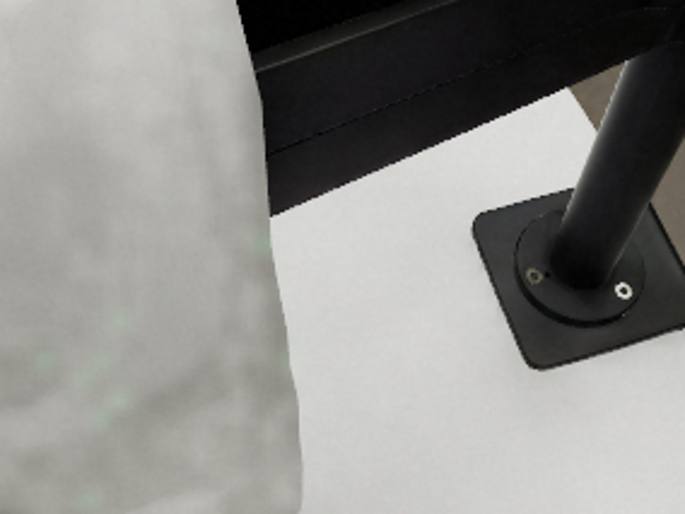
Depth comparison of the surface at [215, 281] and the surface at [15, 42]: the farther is the surface at [215, 281].
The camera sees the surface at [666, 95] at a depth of 9.8 inches.
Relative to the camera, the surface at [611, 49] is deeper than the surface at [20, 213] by 2.7 inches.
